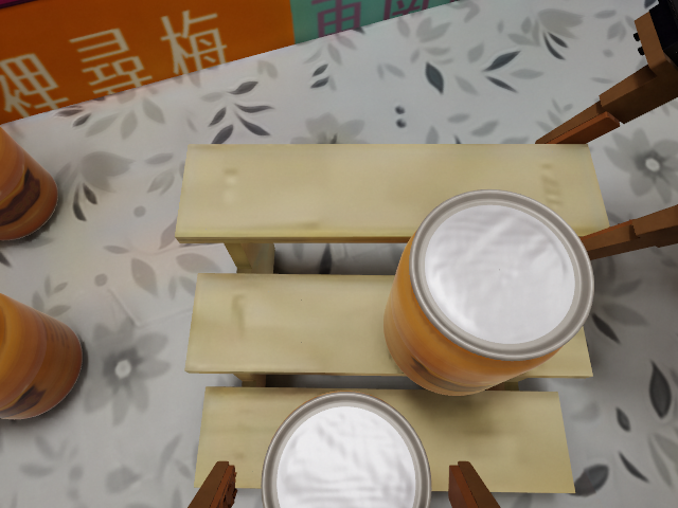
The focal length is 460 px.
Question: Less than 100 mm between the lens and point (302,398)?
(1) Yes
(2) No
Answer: 2

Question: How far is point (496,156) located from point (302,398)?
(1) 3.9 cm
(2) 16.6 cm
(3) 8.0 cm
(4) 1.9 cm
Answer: 2

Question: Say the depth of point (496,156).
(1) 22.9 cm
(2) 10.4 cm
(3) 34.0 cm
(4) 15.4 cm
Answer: 1

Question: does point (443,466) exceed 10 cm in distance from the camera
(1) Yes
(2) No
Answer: 1

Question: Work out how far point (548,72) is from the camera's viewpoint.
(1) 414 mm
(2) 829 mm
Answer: 1

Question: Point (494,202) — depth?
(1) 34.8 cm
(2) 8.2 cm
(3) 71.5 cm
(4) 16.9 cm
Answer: 4

